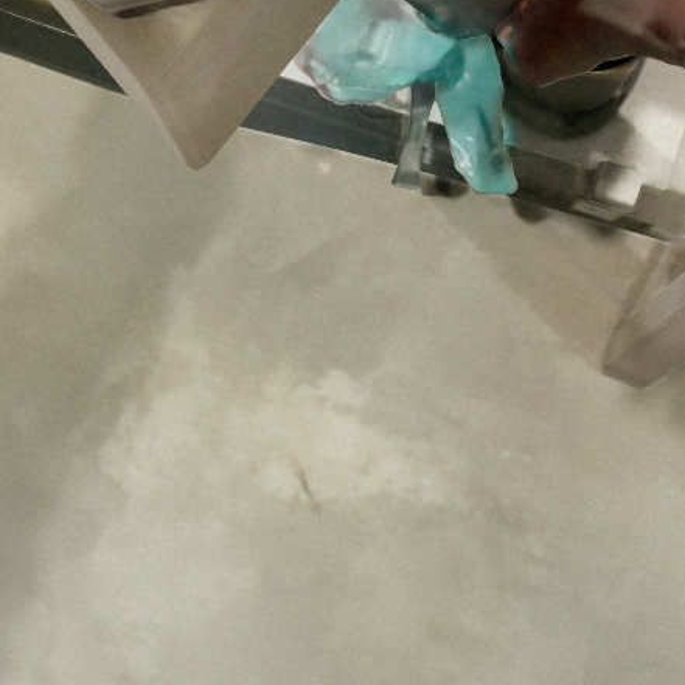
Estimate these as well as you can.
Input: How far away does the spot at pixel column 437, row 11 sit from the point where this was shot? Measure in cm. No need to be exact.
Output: Looks like 82 centimetres.
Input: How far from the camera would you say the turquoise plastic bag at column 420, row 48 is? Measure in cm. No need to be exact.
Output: About 82 centimetres from the camera.
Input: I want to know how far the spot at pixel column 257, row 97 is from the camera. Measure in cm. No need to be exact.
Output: It's about 29 centimetres away.
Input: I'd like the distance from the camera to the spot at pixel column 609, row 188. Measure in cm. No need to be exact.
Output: Around 95 centimetres.
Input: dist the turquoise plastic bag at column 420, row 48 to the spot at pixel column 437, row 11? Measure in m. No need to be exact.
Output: Approximately 0.04 metres.
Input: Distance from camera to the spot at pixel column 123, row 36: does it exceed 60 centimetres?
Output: No
